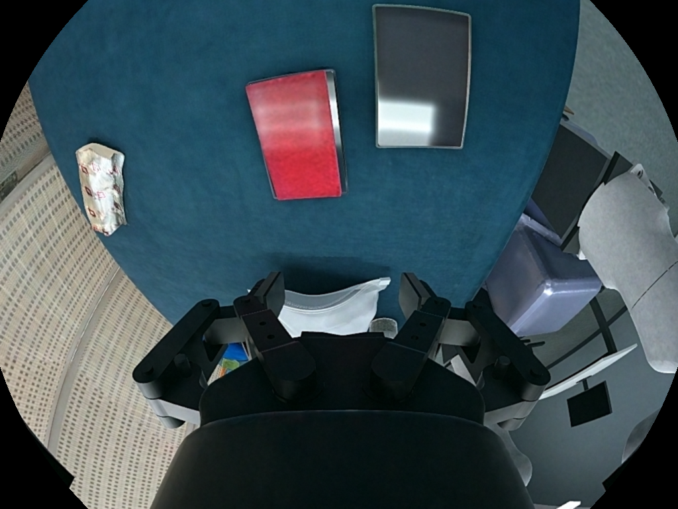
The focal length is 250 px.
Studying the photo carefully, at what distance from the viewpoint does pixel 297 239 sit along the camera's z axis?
297 mm

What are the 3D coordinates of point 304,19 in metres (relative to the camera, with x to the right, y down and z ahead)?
(-0.026, -0.177, 0.124)

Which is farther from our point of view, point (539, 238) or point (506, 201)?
point (539, 238)

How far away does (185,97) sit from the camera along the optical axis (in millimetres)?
168

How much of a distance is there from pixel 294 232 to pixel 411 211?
137 millimetres

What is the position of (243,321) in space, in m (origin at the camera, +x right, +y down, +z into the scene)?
(-0.034, 0.024, 0.082)

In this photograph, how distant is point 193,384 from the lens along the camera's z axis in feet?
0.207

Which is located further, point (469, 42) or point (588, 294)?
point (588, 294)

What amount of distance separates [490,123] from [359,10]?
0.478 ft

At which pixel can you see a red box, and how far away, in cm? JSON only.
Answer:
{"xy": [294, 101], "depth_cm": 16.9}

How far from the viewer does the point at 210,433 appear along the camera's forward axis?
0.026m

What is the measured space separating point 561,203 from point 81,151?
0.663 metres

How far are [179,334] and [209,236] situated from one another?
0.260 meters

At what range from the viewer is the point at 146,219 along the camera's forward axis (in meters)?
0.287

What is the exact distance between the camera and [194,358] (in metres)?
0.077

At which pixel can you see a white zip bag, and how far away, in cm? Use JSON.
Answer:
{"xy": [318, 324], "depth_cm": 29.4}

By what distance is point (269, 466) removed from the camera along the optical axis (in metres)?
0.019

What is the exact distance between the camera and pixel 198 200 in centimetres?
26.0

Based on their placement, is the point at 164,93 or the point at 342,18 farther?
the point at 164,93
